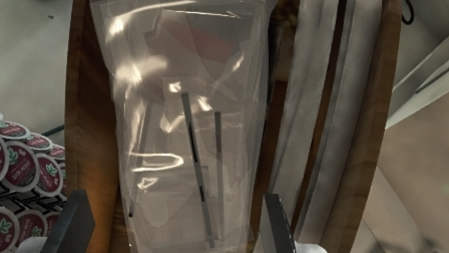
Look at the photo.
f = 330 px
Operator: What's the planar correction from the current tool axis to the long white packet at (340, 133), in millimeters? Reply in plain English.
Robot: For the TCP to aim directly at the long white packet at (340, 133), the required in-plane correction is 87 millimetres to the right and 10 millimetres up.
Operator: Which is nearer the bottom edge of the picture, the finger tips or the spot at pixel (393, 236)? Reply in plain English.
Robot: The spot at pixel (393, 236) is closer to the bottom edge than the finger tips.
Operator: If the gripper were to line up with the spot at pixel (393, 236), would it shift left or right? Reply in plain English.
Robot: Relative to the end effector, the spot at pixel (393, 236) falls on the right.
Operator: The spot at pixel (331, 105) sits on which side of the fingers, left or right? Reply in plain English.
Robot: The spot at pixel (331, 105) lies to the gripper's right.
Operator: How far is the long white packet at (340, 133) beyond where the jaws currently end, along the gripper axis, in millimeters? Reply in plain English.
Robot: Counting only the direction the gripper points, the long white packet at (340, 133) is ahead of the jaw tips by 39 millimetres.
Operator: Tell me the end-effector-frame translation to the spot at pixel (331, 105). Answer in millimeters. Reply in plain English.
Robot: In the end effector's own frame, reaching the spot at pixel (331, 105) takes a move of 81 millimetres to the right, 24 millimetres up and 45 millimetres forward.
